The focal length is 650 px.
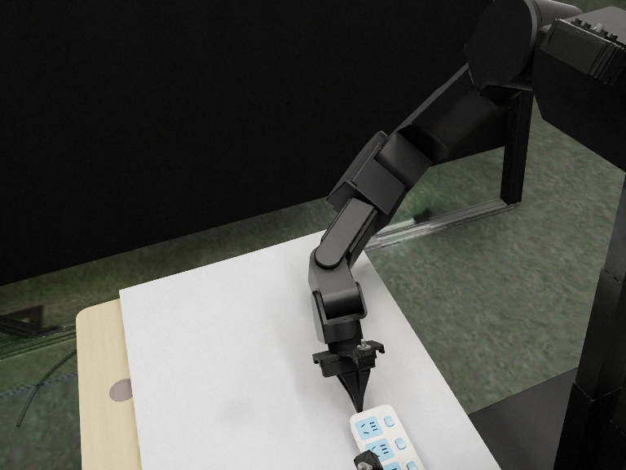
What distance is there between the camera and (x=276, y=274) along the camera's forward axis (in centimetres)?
131.6

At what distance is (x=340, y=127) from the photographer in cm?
219.8

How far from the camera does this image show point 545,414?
1.547m

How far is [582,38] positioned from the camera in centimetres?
64.3

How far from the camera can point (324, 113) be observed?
2.152 meters

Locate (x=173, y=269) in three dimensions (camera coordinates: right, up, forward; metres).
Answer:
(-0.537, -0.133, 2.485)

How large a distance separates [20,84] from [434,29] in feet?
4.161

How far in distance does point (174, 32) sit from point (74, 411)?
1.184 meters

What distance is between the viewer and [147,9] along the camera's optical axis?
70.49 inches

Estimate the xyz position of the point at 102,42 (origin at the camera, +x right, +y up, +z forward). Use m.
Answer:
(-0.585, 0.533, 1.795)

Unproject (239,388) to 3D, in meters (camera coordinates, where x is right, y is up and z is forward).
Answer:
(-0.125, -0.261, 1.098)

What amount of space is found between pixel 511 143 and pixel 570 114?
166.3 cm

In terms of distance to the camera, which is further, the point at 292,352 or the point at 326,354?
the point at 292,352

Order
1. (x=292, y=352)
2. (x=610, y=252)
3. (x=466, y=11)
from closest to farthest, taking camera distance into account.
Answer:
(x=610, y=252) < (x=292, y=352) < (x=466, y=11)

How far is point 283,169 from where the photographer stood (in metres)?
2.225

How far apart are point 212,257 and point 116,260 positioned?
0.392 meters

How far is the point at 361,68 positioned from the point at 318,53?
161mm

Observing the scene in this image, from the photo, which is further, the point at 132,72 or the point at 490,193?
the point at 490,193

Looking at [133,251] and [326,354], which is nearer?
[326,354]

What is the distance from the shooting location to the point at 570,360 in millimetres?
1956

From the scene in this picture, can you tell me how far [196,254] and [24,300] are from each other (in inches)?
25.82

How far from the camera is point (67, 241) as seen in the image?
2.119 metres

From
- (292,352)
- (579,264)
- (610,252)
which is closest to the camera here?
(610,252)
